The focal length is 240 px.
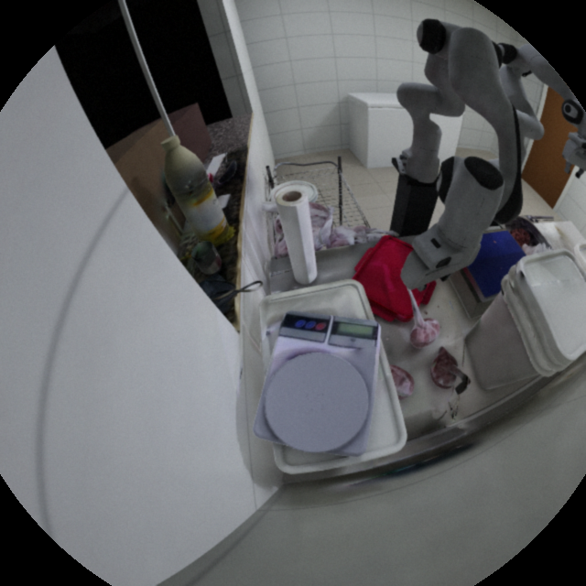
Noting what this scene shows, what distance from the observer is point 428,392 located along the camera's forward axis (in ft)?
1.626

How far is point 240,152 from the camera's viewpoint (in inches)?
32.52

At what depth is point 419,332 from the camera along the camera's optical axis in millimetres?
522

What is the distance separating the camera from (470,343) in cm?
50.8

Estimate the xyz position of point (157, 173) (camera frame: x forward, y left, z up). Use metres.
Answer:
(0.458, 0.328, 0.289)

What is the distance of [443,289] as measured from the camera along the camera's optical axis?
0.641 m

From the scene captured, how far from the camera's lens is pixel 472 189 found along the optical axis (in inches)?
9.59

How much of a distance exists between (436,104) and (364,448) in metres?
0.940

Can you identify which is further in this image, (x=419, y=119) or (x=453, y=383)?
(x=419, y=119)

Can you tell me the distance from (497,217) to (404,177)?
597mm

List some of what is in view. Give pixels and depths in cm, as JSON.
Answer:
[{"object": "small kitchen scale", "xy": [341, 373], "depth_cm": 29.6}, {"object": "yellow cooking oil bottle", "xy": [198, 189], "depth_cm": 40.1}]

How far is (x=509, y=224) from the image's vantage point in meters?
0.655

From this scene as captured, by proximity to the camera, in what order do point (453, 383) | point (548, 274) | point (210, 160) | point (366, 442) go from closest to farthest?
point (366, 442) < point (548, 274) < point (453, 383) < point (210, 160)

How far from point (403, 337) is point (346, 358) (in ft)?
1.161

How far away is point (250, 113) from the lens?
124.3cm

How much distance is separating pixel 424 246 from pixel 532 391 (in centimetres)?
50.0

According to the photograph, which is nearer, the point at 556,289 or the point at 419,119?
the point at 556,289

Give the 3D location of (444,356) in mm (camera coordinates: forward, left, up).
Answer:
(498, -381, -160)
